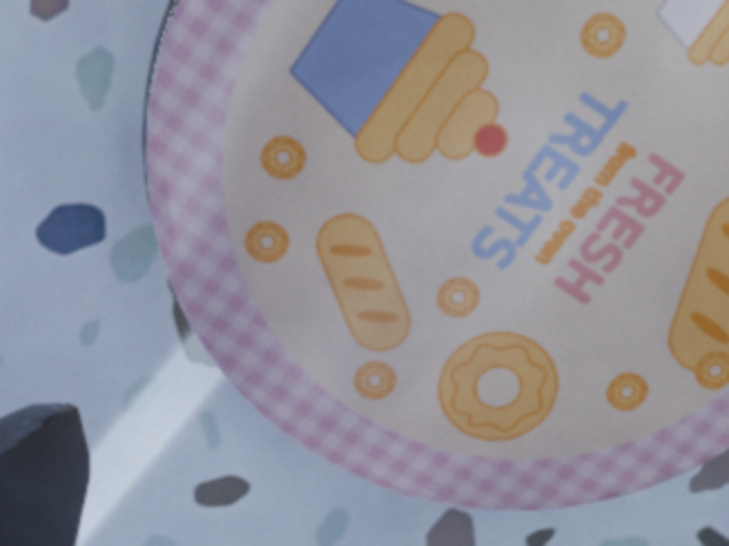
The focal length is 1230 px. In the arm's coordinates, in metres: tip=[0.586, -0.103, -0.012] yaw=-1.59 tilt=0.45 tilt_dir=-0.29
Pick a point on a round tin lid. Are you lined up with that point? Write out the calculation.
Round tin lid: at (531, 239)
Where the gripper would land: (373, 201)
Offset right in the picture ≈ 0.027 m
Offset up in the picture ≈ -0.007 m
Picture right, in the arm's axes = (cos(yaw), sin(yaw)) = (cos(-1.59), sin(-1.59)) = (-0.019, -1.000)
Picture up, in the arm's axes = (-sin(yaw), cos(yaw)) = (1.000, -0.019)
Move = offset right · picture right + offset up · picture up = 0.027 · (-0.019, -1.000) + (-0.007) · (1.000, -0.019) = (-0.008, -0.027) m
Goal = tip + move = (0.586, -0.103) + (-0.008, -0.027) = (0.578, -0.130) m
Length of the move = √((-0.008)² + (-0.027)²) = 0.028 m
Lined up (within 0.02 m)? 0.028 ≥ 0.02, so no
